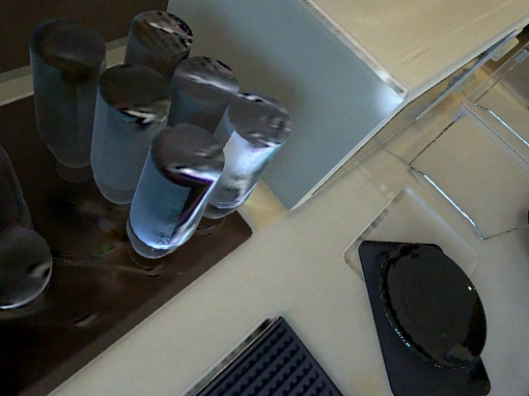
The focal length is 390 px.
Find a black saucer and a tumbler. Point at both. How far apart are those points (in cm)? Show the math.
Black saucer: pixel (410, 298), depth ≈ 50.5 cm
Tumbler: pixel (157, 200), depth ≈ 30.3 cm
Gap in the image plane ≈ 33.1 cm
Depth gap = 50.5 - 30.3 = 20.2 cm
Straight-line distance = sqrt(gap in the image plane^2 + depth gap^2) = sqrt(33.1^2 + 20.2^2) = 38.8 cm
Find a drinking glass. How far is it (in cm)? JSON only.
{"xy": [143, 250], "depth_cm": 38.0}
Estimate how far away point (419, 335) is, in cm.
47.7
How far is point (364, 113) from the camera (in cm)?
36.1
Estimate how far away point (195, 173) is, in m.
0.287
